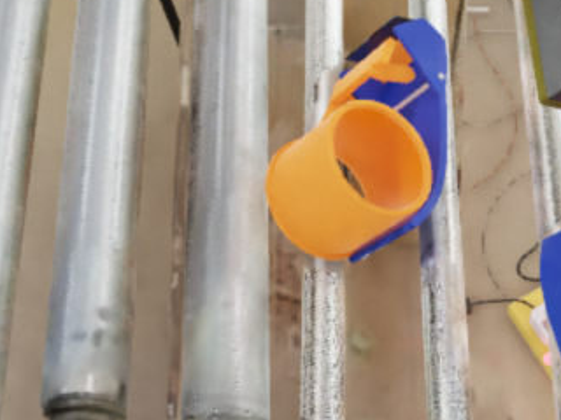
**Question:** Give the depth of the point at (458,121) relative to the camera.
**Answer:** about 104.3 cm

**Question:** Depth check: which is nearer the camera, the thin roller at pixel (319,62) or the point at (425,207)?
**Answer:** the point at (425,207)

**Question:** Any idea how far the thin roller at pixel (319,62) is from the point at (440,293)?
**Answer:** about 17.8 cm

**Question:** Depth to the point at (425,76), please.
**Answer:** about 58.4 cm

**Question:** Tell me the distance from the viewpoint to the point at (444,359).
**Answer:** about 53.7 cm

